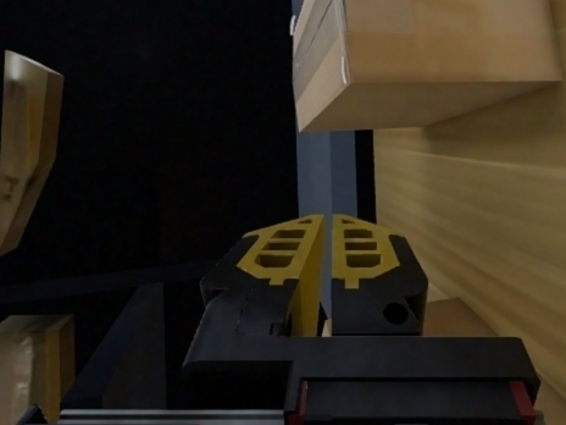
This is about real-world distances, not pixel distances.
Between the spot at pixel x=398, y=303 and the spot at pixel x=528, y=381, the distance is 3.1 centimetres.
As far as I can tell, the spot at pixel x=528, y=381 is 7.5 centimetres from the camera.
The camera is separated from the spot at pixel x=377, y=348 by 8.4 centimetres.
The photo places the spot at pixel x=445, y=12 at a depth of 17.4 centimetres.
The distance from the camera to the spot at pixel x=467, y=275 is 32.3 centimetres.
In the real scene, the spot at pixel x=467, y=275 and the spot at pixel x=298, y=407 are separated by 29.2 centimetres, point to point.
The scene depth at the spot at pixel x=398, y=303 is 9.7 centimetres.
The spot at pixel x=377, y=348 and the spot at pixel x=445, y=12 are 17.5 centimetres apart.
